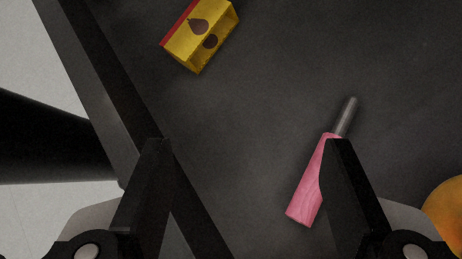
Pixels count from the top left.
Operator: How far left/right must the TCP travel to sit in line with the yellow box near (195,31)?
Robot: 1.9 inches to the left.
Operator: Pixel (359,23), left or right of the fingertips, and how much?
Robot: 4.4 inches to the right.
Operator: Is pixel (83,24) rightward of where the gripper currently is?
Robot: No.
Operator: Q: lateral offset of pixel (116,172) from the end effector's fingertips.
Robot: 3.9 inches to the left.
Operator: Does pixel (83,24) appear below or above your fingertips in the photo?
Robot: Above.
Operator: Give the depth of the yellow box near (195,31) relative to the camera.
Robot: 11.6 inches.
